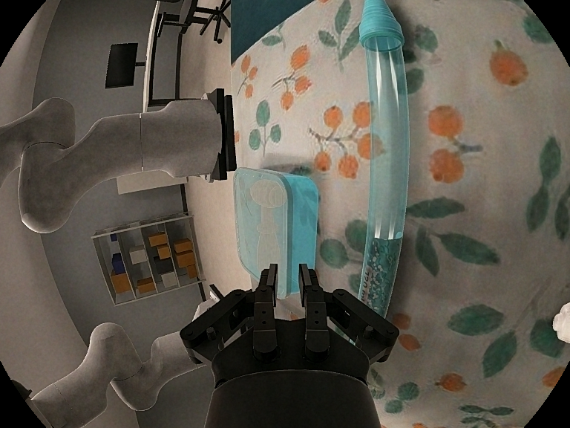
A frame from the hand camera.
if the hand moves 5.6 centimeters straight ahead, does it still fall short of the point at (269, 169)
yes
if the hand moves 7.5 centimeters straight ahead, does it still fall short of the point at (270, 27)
yes
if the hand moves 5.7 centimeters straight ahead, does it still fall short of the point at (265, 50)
yes
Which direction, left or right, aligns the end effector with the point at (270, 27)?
left
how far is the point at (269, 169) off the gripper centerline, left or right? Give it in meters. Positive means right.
-0.022
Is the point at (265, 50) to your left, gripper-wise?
yes
